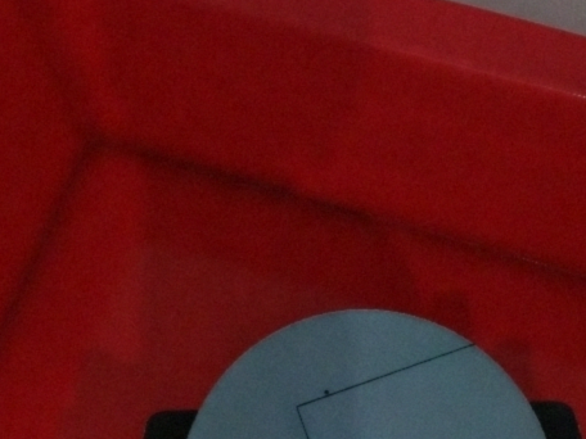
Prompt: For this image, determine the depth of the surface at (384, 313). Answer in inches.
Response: 6.0

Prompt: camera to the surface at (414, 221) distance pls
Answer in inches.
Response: 9.7

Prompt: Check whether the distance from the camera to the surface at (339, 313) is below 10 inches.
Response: Yes

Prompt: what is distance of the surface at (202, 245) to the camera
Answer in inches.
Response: 9.8

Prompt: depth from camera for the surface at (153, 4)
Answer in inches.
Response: 8.0

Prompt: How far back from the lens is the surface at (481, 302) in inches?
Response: 9.5

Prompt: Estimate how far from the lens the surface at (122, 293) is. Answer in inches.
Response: 9.6

